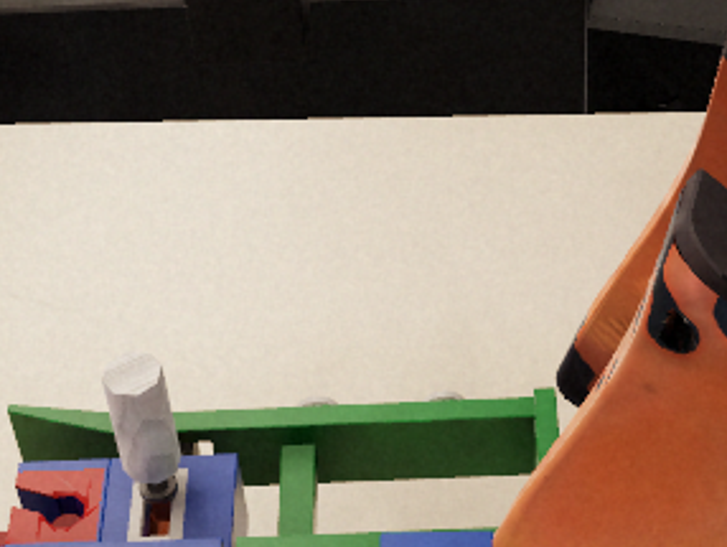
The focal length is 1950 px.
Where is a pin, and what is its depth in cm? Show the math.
Pixel: (153, 415)
Endpoints: (117, 443), (174, 429)
Apparent size = √((174 − 117)² + (443 − 429)²) = 59 px
Physical size ≈ 1.3 cm
Depth = focal length × physical size / apparent size = 1950 × 1.3 / 59 = 43.0 cm
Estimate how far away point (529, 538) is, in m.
0.305
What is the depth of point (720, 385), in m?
0.268
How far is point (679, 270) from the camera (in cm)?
26.0
